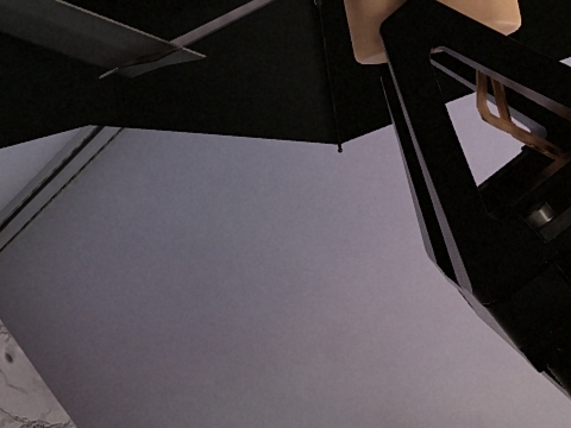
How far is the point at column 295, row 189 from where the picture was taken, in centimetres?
77.2 cm
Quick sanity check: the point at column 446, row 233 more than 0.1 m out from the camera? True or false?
True
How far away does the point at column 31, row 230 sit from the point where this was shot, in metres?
0.852 m
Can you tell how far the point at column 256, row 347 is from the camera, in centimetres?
77.2 cm
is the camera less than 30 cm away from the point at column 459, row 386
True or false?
False
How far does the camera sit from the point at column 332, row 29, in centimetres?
53.4 cm
